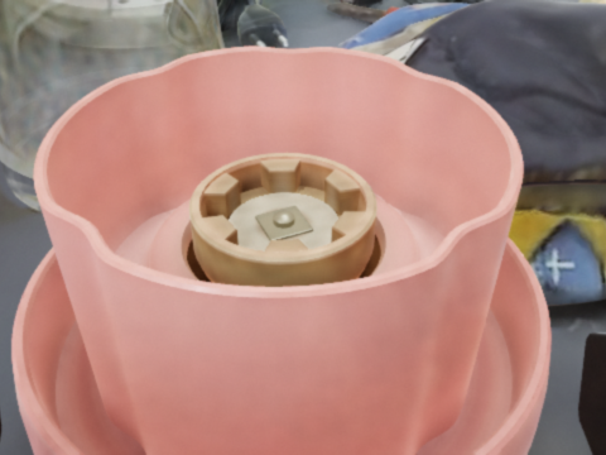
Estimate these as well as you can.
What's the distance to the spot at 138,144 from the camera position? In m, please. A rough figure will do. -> approximately 0.15 m
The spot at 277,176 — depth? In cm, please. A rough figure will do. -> approximately 14 cm
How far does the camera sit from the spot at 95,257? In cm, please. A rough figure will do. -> approximately 9 cm
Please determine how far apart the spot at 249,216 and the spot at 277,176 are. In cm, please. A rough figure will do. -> approximately 1 cm
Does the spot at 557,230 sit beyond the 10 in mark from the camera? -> no
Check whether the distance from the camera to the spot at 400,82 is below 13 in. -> yes
